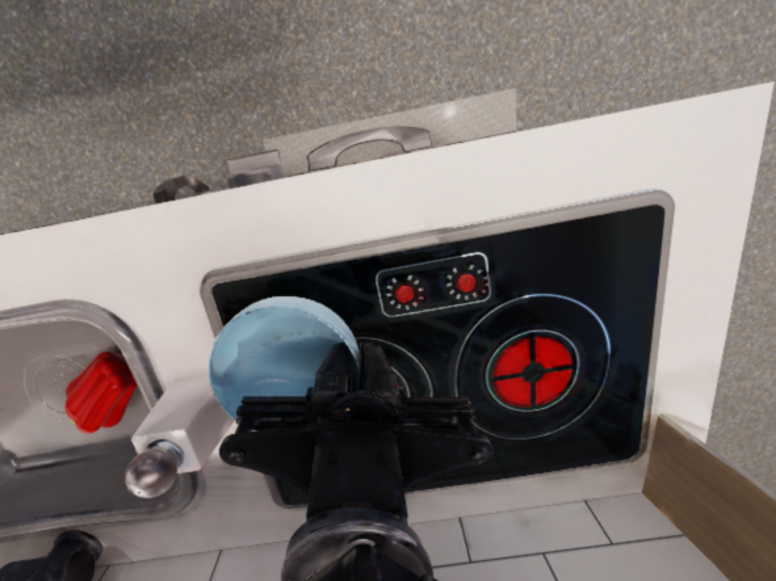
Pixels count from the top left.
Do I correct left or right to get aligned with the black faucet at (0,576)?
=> left
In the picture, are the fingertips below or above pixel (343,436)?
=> above
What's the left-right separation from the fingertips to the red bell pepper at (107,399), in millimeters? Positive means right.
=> -200
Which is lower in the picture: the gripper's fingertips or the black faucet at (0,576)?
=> the black faucet at (0,576)
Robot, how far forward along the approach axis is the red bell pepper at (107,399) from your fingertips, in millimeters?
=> 73
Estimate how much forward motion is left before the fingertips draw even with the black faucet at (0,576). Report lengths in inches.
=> 0.8
